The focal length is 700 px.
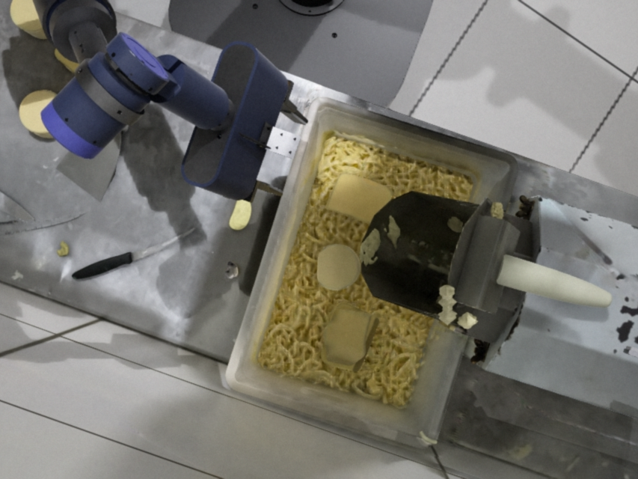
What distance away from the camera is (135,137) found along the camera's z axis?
118.9 centimetres

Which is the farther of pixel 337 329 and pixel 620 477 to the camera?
pixel 620 477

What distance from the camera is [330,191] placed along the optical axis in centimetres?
114.6

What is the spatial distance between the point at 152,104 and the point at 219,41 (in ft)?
1.623

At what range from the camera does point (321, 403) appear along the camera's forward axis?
103.5 cm

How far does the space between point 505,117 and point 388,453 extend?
133.5cm

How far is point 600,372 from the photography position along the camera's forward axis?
33.34 inches

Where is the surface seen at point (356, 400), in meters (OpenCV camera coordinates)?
(0.059, 0.253, 1.101)

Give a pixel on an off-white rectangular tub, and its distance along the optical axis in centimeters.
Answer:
(402, 135), 104.8 centimeters

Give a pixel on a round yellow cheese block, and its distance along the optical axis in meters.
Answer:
(345, 262), 1.097 meters

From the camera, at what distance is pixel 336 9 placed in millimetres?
1636

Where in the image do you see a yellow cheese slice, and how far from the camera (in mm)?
(240, 220), 1190 mm

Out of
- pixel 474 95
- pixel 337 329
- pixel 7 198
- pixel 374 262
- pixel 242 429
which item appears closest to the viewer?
pixel 242 429

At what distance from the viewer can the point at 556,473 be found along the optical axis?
1.181 meters

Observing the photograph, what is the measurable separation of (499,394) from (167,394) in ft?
1.916

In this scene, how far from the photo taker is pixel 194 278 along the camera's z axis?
118.9 centimetres

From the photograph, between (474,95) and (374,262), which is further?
(474,95)

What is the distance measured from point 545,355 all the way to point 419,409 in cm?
28.2

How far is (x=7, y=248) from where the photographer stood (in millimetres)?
1180

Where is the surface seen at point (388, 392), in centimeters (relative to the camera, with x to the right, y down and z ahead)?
(11.3, 24.8, 113.9)
